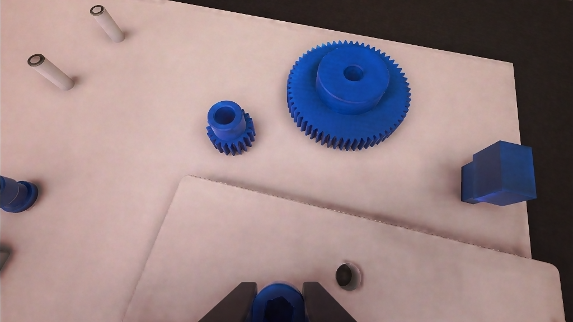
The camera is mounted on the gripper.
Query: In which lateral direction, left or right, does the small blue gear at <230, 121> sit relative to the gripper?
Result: Confirmed: left.
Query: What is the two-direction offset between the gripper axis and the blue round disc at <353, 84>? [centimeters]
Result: It's 3.3 cm to the right and 6.6 cm up in the gripper's frame.
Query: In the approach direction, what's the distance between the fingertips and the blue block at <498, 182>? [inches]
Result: The blue block at <498, 182> is 1.2 in ahead.
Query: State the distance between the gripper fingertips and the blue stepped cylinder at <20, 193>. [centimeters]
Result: 12.5 cm from the fingertips.
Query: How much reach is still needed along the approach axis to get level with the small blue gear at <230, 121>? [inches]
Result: Around 2.5 in forward.
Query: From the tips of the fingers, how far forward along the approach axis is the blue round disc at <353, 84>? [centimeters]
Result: Looks like 5.7 cm.
